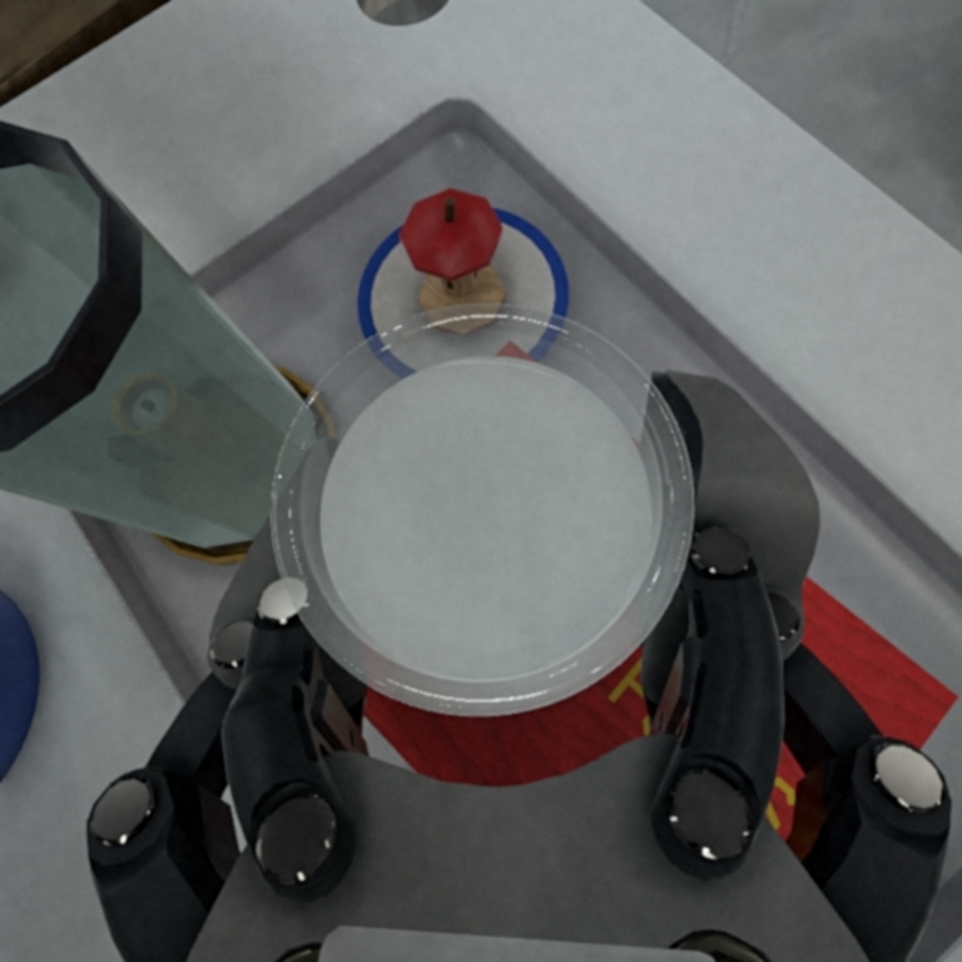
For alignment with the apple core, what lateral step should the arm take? Left 14 mm
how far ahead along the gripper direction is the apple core 115 mm
